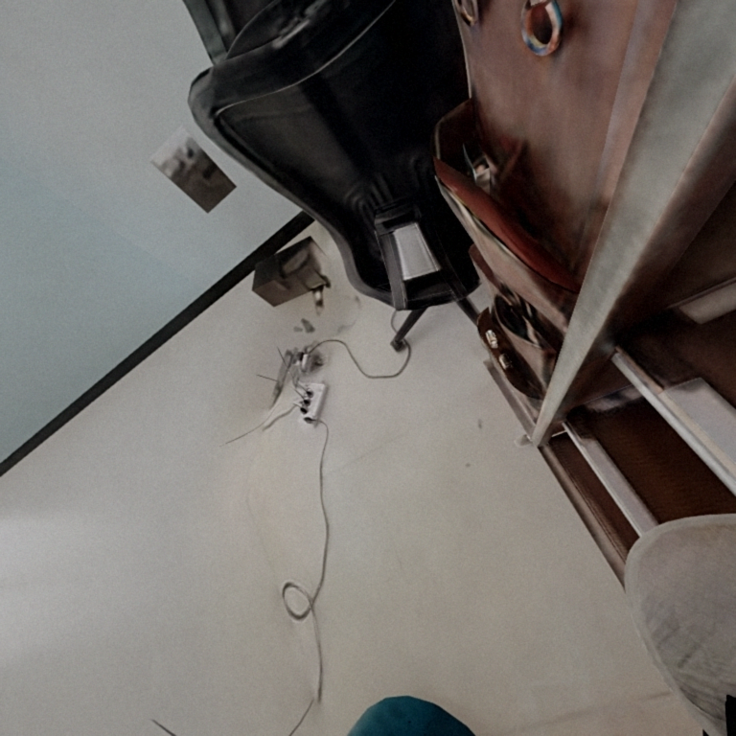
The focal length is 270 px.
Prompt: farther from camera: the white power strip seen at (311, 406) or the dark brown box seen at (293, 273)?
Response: the dark brown box

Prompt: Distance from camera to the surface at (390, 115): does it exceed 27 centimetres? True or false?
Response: true

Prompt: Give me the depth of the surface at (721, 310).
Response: roughly 21.4 centimetres

